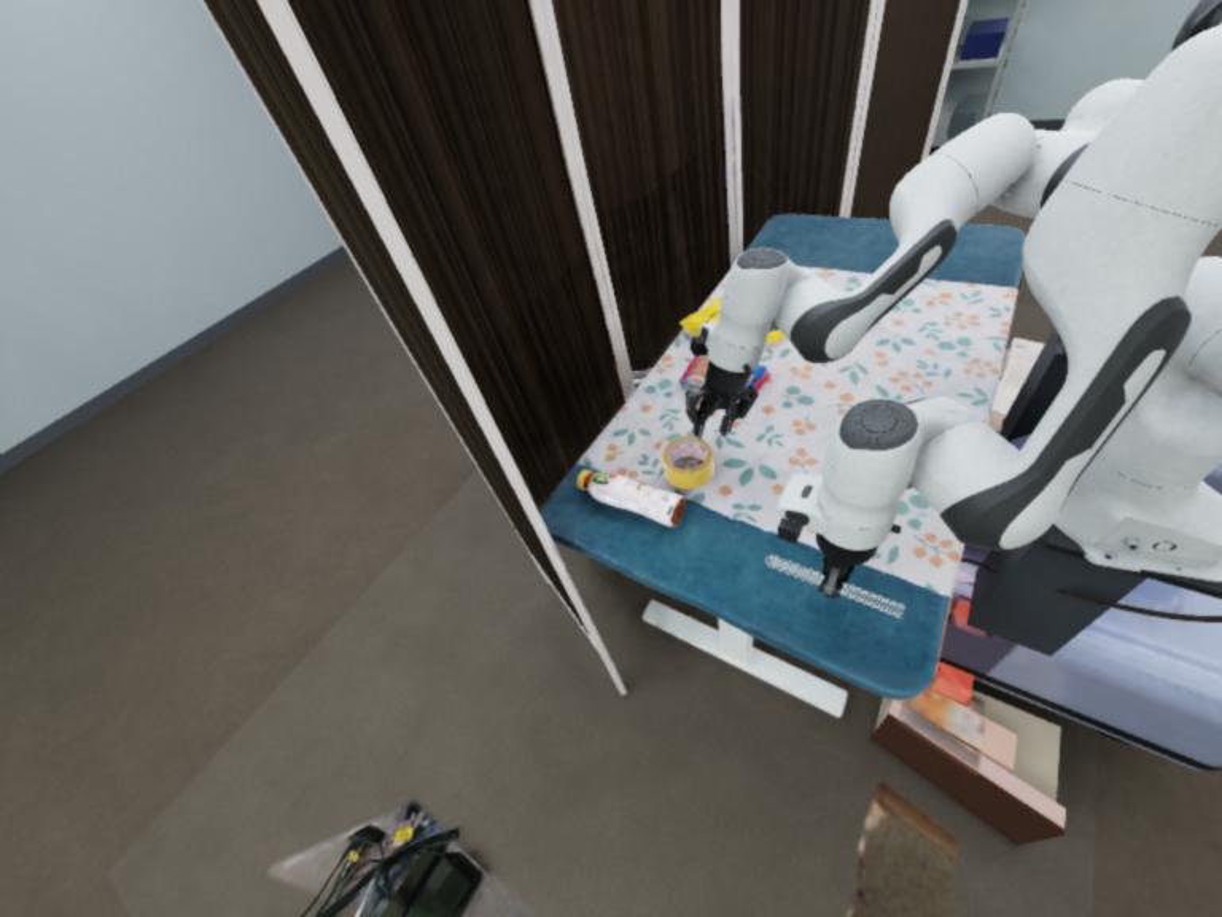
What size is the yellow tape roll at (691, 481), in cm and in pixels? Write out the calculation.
Physical size ≈ 10.9 cm
Opposite edges: (688, 436), (688, 488)
Apparent size = 488 − 436 = 52 px
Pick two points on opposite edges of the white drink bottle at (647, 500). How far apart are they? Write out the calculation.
Physical size ≈ 20.7 cm
Opposite edges: (584, 480), (684, 513)
Apparent size = √((684 − 584)² + (513 − 480)²) = 105 px
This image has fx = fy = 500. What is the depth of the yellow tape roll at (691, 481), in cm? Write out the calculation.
Depth = focal length × physical size / apparent size = 500 × 10.9 / 52 = 104.8 cm
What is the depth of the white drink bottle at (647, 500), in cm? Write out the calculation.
Depth = focal length × physical size / apparent size = 500 × 20.7 / 105 = 98.6 cm
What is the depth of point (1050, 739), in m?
1.090
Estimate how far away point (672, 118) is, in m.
1.465
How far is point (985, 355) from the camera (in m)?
1.077
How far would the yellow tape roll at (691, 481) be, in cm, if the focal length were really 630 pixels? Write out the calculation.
Depth = focal length × physical size / apparent size = 630 × 10.9 / 52 = 132.1 cm
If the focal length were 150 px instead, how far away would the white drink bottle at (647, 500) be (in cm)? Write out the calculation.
Depth = focal length × physical size / apparent size = 150 × 20.7 / 105 = 29.6 cm
